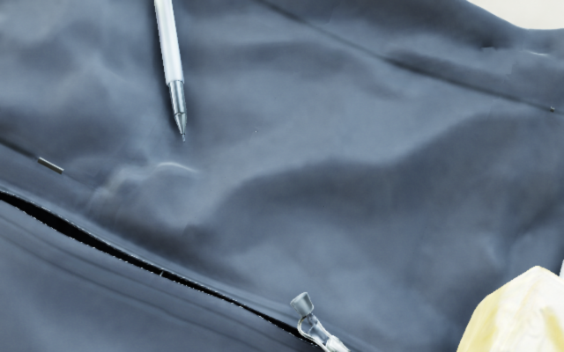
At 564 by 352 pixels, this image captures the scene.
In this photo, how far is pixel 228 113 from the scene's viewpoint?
36.3 centimetres

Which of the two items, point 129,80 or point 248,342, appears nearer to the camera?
point 248,342

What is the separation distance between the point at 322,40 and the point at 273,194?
10.0 cm

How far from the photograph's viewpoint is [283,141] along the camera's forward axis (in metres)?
0.35

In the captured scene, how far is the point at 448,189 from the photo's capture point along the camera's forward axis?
1.191 feet

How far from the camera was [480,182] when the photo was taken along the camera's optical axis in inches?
14.32

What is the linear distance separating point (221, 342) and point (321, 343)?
4.6 cm

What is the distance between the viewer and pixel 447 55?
377mm

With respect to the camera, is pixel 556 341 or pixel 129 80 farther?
pixel 129 80

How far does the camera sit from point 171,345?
0.31m

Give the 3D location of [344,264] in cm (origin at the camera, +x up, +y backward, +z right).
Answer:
(-4.4, -33.8, 3.1)

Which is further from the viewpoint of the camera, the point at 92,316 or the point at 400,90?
the point at 400,90

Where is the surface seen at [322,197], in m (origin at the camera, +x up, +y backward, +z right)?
(-0.011, -0.346, 0.021)

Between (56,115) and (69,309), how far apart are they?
96 mm

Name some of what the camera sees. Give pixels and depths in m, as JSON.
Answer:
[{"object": "mechanical pencil", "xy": [172, 49], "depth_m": 0.367}]

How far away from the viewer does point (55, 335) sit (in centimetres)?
30.5

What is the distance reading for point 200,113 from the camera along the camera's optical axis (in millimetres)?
364

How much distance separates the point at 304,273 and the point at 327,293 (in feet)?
0.05
